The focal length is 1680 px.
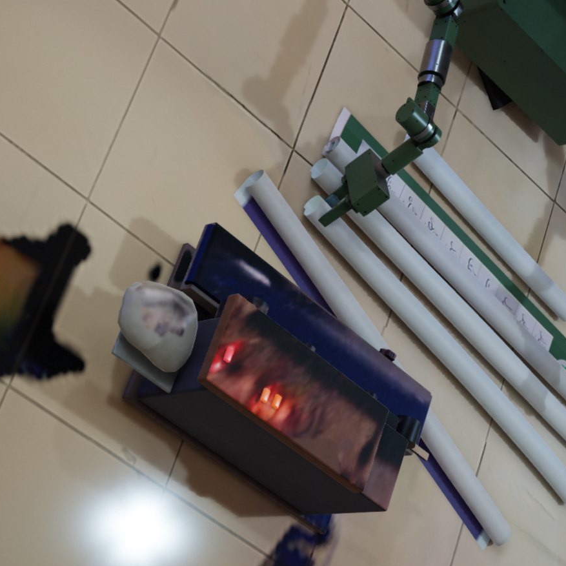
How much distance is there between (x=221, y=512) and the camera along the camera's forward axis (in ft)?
10.929

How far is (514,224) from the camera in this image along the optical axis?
4096 mm

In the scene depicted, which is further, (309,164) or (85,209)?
(309,164)

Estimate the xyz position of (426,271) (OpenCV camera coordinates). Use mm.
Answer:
(324, -26, 3777)

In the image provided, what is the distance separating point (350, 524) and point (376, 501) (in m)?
0.303

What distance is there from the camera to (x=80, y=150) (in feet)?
10.529

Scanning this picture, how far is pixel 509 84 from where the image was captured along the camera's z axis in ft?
13.162

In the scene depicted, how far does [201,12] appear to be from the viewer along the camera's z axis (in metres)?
3.474

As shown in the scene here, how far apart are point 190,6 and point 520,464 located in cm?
136.3

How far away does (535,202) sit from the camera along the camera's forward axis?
4166mm

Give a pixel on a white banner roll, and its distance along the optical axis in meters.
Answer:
(343, 241), 3.611 meters

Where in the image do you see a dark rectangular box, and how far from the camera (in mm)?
(279, 398), 3112 mm

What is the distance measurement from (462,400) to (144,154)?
1029 mm

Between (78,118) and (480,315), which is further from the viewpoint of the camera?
(480,315)

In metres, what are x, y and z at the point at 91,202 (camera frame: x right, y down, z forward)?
(-0.366, -0.153, 3.212)

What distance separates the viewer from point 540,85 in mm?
3976

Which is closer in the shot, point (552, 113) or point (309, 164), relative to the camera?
point (309, 164)

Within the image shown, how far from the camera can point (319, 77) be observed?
12.110 feet

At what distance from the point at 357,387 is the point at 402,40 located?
3.290 ft
